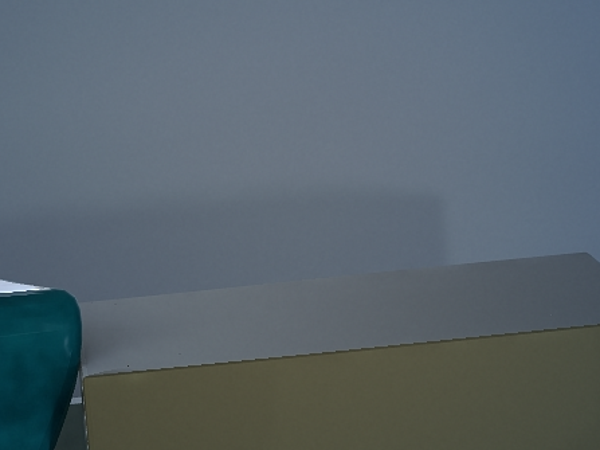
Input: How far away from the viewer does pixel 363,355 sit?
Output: ~223 cm
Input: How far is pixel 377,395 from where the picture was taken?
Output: ~223 cm
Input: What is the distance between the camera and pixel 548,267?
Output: ~249 cm
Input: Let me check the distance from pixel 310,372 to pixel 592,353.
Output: ~18 cm
